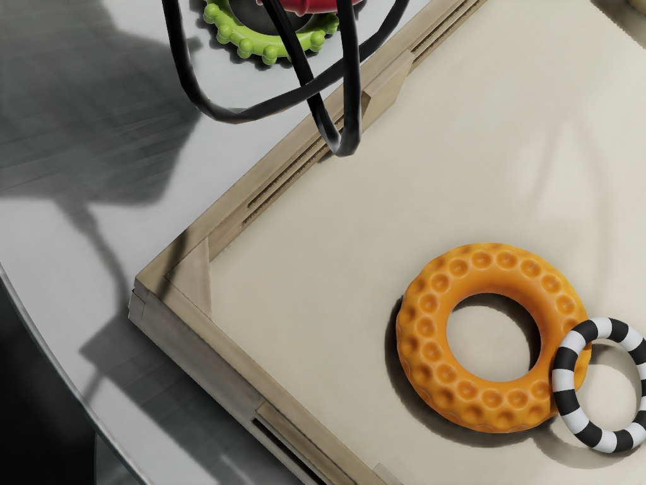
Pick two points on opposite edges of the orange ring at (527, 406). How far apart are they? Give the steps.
Real size: about 8.7 cm
Edge pixels: (459, 424), (514, 246)
Size in the image = sqrt((514 - 459)^2 + (424 - 246)^2) = 186 px
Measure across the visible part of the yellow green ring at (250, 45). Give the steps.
Real size: about 4.1 cm
Edge pixels: (205, 8), (276, 58)
Size in the image = sqrt((276 - 205)^2 + (58 - 8)^2) = 87 px
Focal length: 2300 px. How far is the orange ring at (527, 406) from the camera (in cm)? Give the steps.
Depth = focal length * real size / size in the image = 2300 * 8.7 / 186 = 107.6 cm
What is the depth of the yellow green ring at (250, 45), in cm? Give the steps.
Depth = focal length * real size / size in the image = 2300 * 4.1 / 87 = 108.4 cm
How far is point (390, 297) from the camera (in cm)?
104.4
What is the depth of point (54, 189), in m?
1.043
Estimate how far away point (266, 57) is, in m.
1.073
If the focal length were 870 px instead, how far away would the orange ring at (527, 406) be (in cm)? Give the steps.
Depth = focal length * real size / size in the image = 870 * 8.7 / 186 = 40.7 cm
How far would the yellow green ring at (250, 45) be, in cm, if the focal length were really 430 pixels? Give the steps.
Depth = focal length * real size / size in the image = 430 * 4.1 / 87 = 20.3 cm
